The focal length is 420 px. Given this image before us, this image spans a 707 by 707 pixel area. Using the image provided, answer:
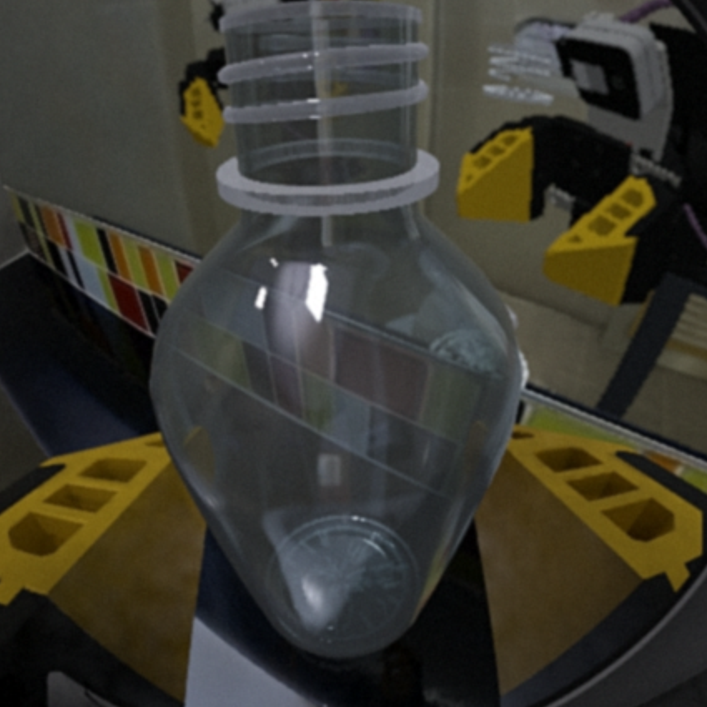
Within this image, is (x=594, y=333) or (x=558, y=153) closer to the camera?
(x=558, y=153)

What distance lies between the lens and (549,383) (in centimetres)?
13.8

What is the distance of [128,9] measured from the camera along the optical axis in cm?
12.8

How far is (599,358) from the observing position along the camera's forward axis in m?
0.12

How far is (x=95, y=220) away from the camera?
0.26m

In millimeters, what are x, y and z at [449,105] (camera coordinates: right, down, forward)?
(28, -68, 101)

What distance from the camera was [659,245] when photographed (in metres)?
0.09

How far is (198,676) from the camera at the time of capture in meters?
0.26

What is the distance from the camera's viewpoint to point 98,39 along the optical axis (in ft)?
0.48

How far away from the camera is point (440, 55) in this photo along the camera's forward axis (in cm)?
9.2

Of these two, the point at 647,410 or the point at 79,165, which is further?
the point at 79,165

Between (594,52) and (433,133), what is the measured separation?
0.173 feet

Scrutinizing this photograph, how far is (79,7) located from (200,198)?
5.81 inches

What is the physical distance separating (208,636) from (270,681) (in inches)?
2.53

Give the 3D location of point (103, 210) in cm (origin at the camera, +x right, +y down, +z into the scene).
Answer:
(-17.0, -9.6, 24.0)

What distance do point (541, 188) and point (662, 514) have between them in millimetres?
87

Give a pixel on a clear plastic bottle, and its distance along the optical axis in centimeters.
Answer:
(408, 373), 4.7 centimeters

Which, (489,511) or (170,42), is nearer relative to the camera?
(489,511)
